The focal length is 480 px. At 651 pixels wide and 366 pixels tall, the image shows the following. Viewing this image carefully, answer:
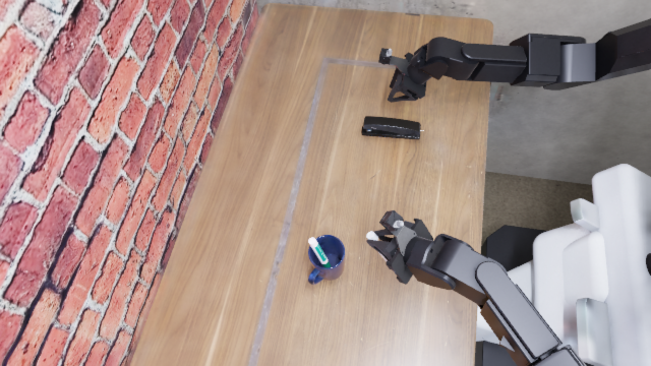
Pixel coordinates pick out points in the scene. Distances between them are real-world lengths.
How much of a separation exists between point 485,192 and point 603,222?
3.278 ft

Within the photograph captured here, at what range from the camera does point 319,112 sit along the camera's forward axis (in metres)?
1.366

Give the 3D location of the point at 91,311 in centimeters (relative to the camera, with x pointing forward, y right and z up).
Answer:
(91.8, -44.6, -24.5)

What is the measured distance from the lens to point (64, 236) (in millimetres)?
812

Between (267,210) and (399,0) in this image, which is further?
(399,0)

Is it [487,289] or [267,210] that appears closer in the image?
[487,289]

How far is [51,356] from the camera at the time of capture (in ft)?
2.713

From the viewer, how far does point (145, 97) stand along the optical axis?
3.295ft

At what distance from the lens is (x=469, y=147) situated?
1268 mm

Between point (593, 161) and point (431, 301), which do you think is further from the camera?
point (593, 161)

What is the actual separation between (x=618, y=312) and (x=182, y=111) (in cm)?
108.8

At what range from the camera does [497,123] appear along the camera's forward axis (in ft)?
6.248

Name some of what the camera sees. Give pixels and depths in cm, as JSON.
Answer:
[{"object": "black stapler", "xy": [376, 129], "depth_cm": 128.4}]

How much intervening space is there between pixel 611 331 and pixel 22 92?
3.941 ft

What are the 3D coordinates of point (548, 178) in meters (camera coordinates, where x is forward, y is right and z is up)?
(2.157, 0.998, 0.020)

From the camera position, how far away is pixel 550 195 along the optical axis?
2124 mm

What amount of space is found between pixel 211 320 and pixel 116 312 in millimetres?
205

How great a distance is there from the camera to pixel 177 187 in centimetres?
119.3
